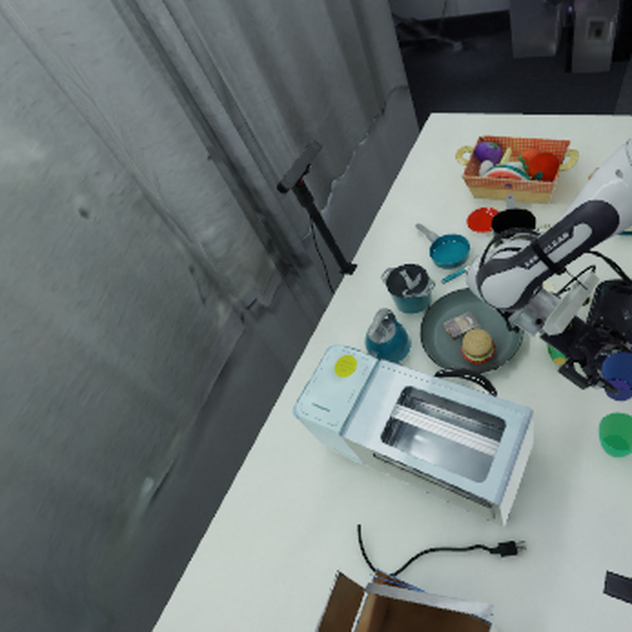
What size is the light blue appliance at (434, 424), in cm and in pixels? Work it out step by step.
Physical span ~ 45.4 cm
Opposite edges: (314, 371), (526, 465)
Span in pixels = sqrt((526 - 314)**2 + (465 - 371)**2) = 232 px
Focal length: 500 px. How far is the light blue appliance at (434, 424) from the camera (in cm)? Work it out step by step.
Distance from the camera = focal length * physical span / span in pixels = 500 * 45.4 / 232 = 97.8 cm
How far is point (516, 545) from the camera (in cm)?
95.8
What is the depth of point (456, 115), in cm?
175.7
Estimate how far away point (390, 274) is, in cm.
132.1
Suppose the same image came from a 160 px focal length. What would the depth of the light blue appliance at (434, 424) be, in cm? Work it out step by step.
Distance from the camera = focal length * physical span / span in pixels = 160 * 45.4 / 232 = 31.3 cm
